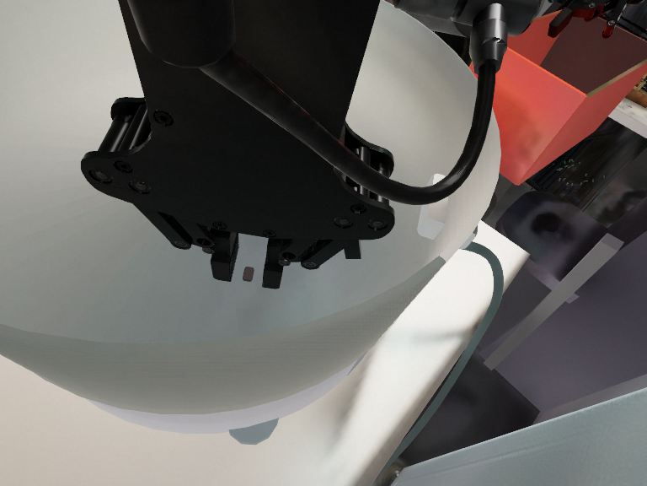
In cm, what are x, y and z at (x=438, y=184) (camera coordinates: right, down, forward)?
(1.9, -1.0, 6.4)

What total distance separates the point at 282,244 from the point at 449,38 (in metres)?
1.211

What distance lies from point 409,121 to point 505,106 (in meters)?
0.101

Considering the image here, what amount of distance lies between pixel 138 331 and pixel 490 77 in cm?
16.0

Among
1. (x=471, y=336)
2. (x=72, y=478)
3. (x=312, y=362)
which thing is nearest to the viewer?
(x=312, y=362)

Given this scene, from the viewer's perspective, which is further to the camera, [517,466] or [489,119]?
[517,466]

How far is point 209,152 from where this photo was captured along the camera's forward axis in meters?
0.094

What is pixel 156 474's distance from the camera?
0.677 ft

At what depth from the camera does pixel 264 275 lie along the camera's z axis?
0.160 meters

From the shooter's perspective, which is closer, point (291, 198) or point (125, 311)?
point (291, 198)

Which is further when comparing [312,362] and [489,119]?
[312,362]

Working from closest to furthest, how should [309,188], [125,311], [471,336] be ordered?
1. [309,188]
2. [125,311]
3. [471,336]

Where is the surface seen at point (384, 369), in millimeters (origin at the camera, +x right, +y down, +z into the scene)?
(42, 87, 261)

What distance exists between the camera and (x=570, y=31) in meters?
0.375

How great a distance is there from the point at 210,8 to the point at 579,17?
453 mm

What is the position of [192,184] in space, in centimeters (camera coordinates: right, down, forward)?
(-3.7, -1.6, 10.5)

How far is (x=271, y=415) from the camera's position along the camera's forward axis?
0.207m

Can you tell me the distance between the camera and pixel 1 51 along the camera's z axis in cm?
20.9

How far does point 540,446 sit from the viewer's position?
0.387m

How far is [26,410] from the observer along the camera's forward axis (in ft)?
0.704

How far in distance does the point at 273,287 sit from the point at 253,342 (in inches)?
2.82

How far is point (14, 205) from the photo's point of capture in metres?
0.190

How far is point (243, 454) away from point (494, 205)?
98.8 centimetres
